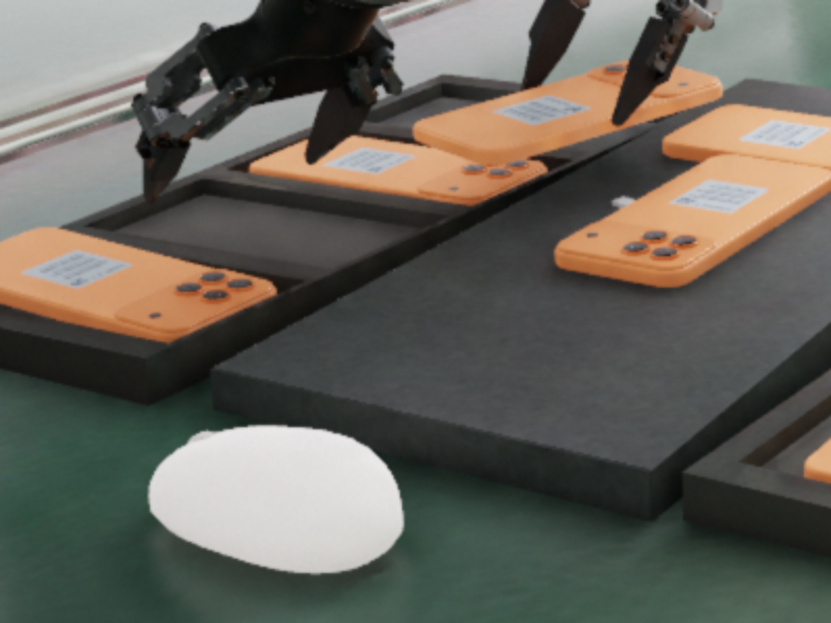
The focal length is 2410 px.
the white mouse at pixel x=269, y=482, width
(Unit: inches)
~2.3in
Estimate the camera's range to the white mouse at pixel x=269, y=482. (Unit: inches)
~36.5in
